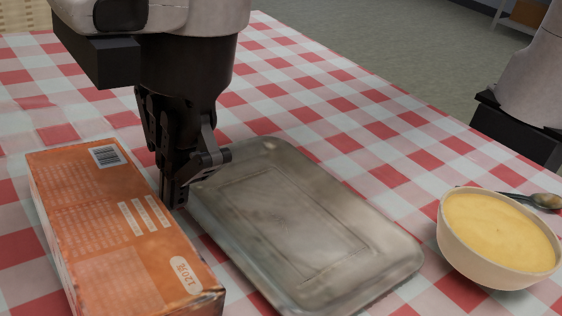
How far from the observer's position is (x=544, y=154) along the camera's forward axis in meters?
0.78

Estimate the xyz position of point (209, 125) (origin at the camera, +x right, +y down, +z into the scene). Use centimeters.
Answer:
(-5.2, -2.4, 33.9)

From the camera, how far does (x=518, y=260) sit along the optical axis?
43.1cm

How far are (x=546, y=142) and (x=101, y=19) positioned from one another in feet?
2.44

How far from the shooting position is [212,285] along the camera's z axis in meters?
0.34

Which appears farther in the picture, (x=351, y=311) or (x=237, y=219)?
(x=237, y=219)

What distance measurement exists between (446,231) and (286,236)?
152mm

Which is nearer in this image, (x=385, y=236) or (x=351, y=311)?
(x=351, y=311)

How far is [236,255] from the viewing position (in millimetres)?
415

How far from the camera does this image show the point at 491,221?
1.530 ft

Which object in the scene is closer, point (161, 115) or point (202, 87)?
point (202, 87)

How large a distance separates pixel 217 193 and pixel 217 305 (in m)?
0.17

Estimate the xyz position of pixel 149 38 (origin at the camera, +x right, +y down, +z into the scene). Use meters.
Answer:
(-0.085, -0.077, 0.298)

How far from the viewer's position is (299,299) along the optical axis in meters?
0.41

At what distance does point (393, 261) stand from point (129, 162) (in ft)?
0.90

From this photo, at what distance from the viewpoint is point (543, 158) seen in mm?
782

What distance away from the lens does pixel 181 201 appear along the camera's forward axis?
1.333 feet
